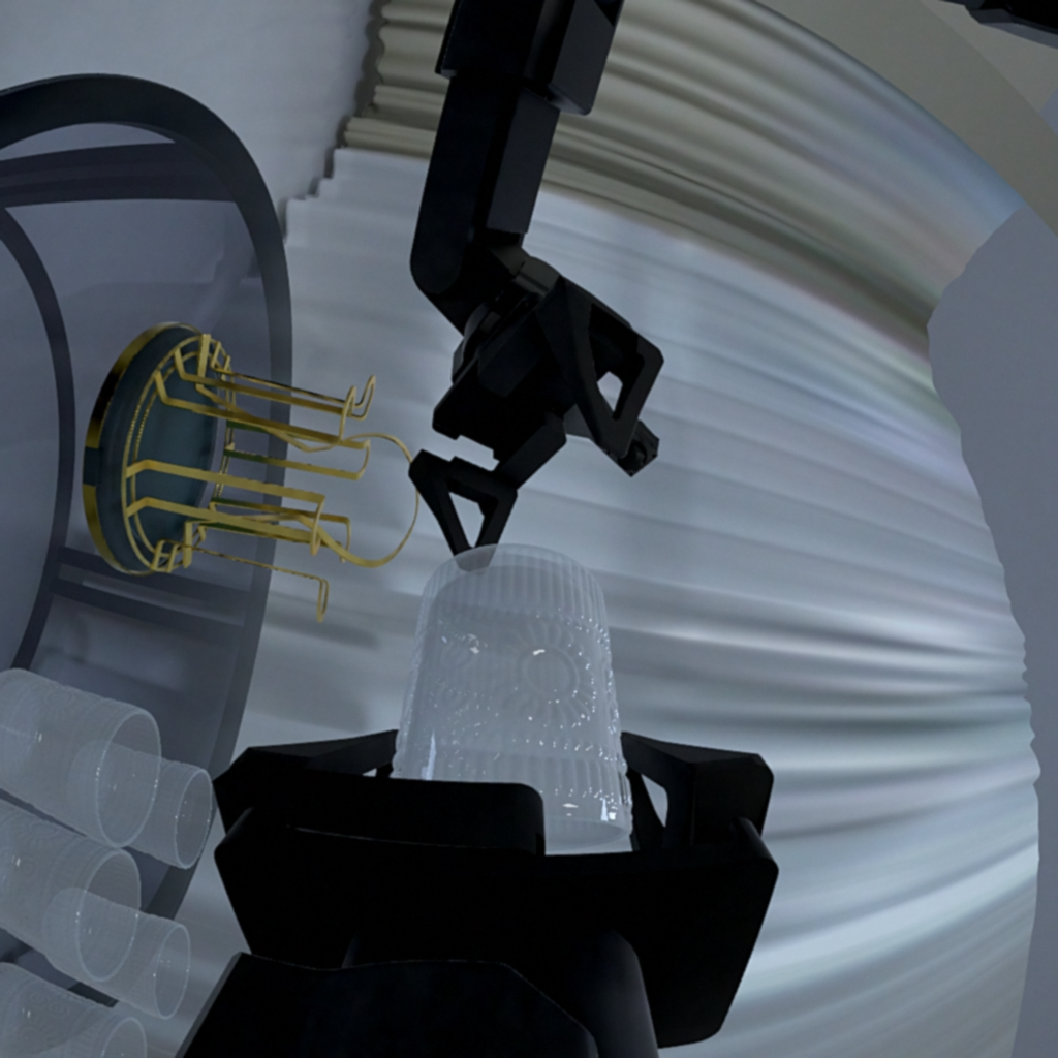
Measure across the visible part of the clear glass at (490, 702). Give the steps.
Real size ≈ 6.8 cm
Endpoints: (401, 715), (614, 685)
Size in pixels = √((614 - 401)² + (715 - 685)²) = 215 px
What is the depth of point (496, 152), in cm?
27.5
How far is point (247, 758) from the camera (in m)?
0.101
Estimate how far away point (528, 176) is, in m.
0.309
